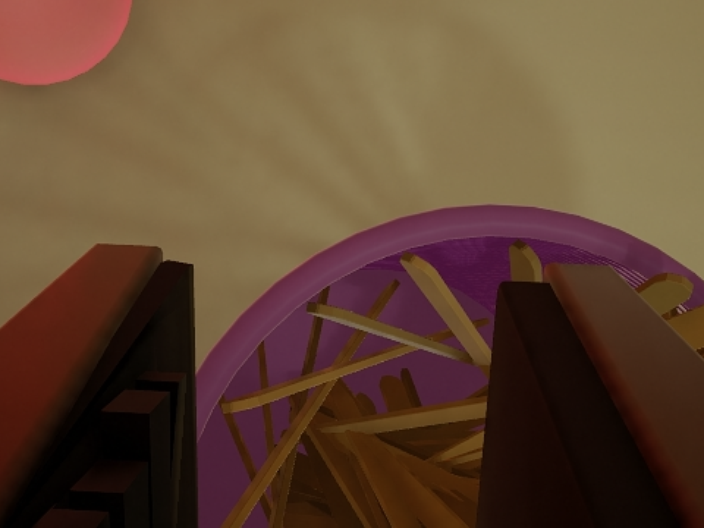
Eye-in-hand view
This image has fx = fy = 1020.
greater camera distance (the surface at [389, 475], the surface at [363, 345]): surface at [363, 345]
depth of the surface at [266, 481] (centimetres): 14.3
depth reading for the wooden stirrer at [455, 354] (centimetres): 17.0
